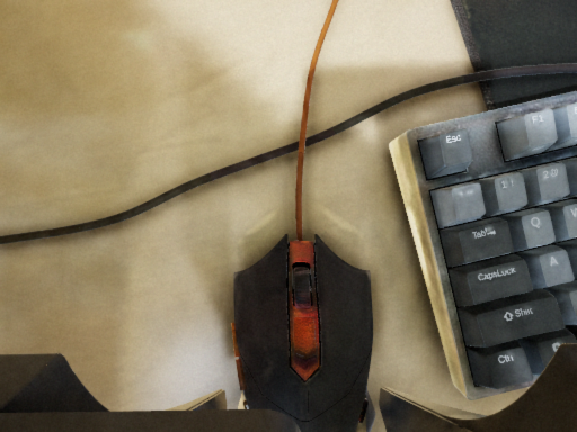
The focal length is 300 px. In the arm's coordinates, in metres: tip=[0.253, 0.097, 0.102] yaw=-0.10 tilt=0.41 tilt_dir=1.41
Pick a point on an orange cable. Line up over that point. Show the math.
Orange cable: at (323, 34)
Going straight down, the gripper lands at: (300, 380)
Gap right in the image ~ 0.020 m
Gap up in the image ~ 0.193 m
Image right, in the arm's axes = (cos(yaw), sin(yaw)) = (cos(-0.10), sin(-0.10)) = (0.995, -0.100)
Image up, in the arm's axes = (-sin(yaw), cos(yaw)) = (0.100, 0.995)
Move = gap right * image right + gap up * image up = 0.020 * (0.995, -0.100) + 0.193 * (0.100, 0.995) = (0.039, 0.190) m
New position = tip + move = (0.253, 0.097) + (0.039, 0.190) = (0.292, 0.287) m
Length of the move = sqrt(0.039**2 + 0.190**2) = 0.194 m
Already lined up (within 0.02 m)? 0.194 >= 0.02, so no
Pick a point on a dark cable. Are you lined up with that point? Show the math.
Dark cable: at (256, 161)
Going straight down, the gripper lands at: (300, 380)
Gap right in the image ~ -0.020 m
Gap up in the image ~ 0.119 m
Image right, in the arm's axes = (cos(yaw), sin(yaw)) = (cos(-0.10), sin(-0.10)) = (0.995, -0.100)
Image up, in the arm's axes = (-sin(yaw), cos(yaw)) = (0.100, 0.995)
Move = gap right * image right + gap up * image up = -0.020 * (0.995, -0.100) + 0.119 * (0.100, 0.995) = (-0.008, 0.120) m
New position = tip + move = (0.253, 0.097) + (-0.008, 0.120) = (0.245, 0.217) m
Length of the move = sqrt((-0.008)**2 + 0.120**2) = 0.120 m
Lined up (within 0.02 m)? 0.120 >= 0.02, so no
